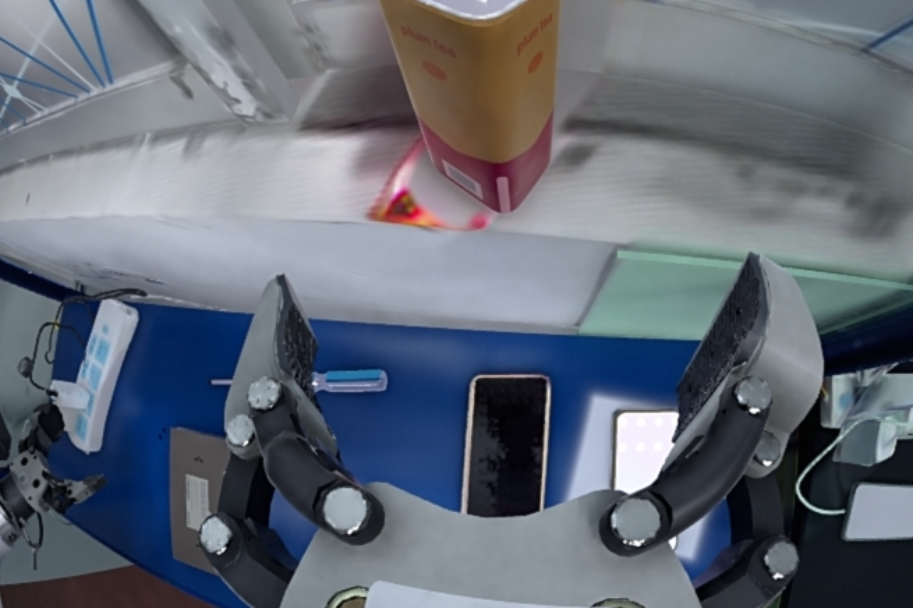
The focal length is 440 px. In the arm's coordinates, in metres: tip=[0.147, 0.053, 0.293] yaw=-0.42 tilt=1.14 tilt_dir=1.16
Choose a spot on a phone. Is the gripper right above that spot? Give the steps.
Phone: at (505, 414)
Spot straight below the gripper: (520, 367)
Error right in the picture ≈ -0.015 m
Error up in the picture ≈ -0.049 m
Picture right, in the arm's axes = (cos(yaw), sin(yaw)) = (cos(-0.42), sin(-0.42)) = (0.913, -0.408)
Picture up, in the arm's axes = (-sin(yaw), cos(yaw)) = (0.408, 0.913)
Move = error right × picture right + error up × picture up = -0.015 × (0.913, -0.408) + (-0.049) × (0.408, 0.913) = (-0.034, -0.039) m
New position = tip + move = (0.147, 0.053) + (-0.034, -0.039) = (0.113, 0.014) m
Distance to move = √((-0.034)² + (-0.039)²) = 0.052 m
Lined up (within 0.02 m)? 0.052 ≥ 0.02, so no
